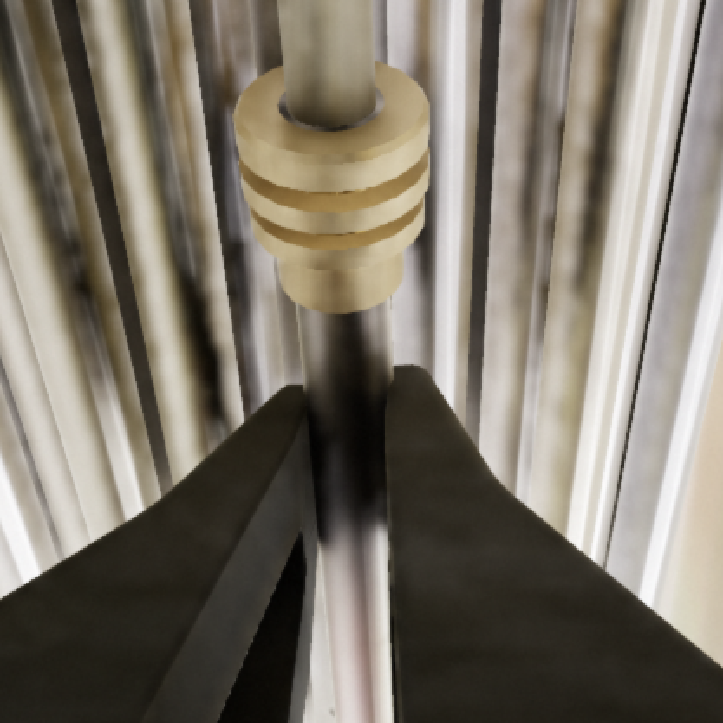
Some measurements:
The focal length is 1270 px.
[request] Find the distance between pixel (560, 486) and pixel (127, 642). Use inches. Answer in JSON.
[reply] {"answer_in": 3}
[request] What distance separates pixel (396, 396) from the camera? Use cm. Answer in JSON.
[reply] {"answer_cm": 11}
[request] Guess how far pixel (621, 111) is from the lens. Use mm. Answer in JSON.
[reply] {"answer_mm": 101}
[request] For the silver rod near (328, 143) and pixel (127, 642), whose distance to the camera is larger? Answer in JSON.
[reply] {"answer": "silver rod near (328, 143)"}
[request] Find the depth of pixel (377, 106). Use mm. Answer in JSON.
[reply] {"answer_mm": 94}
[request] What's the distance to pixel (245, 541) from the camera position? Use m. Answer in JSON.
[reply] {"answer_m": 0.09}
